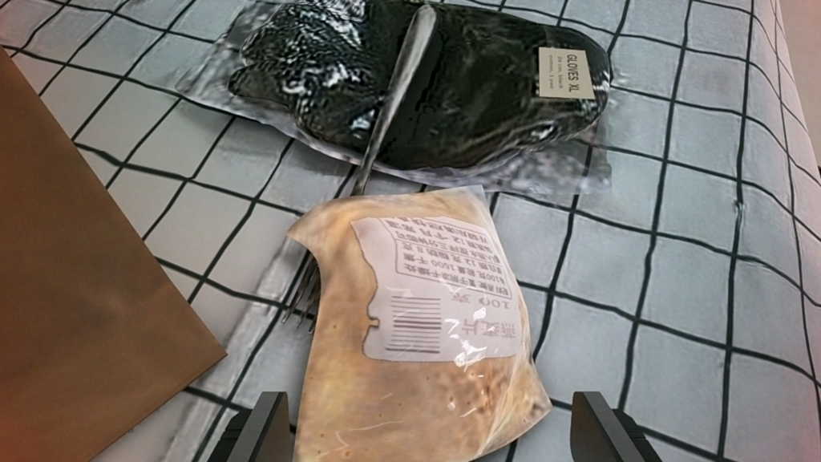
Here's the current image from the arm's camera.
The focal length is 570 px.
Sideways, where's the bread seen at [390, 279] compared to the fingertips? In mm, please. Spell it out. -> Left: thirteen millimetres.
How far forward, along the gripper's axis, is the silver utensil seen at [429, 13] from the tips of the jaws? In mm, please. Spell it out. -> One hundred sixty-five millimetres.
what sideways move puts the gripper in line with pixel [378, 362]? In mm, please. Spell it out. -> Left: seventeen millimetres.
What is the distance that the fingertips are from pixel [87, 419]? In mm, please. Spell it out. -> One hundred twenty-eight millimetres.
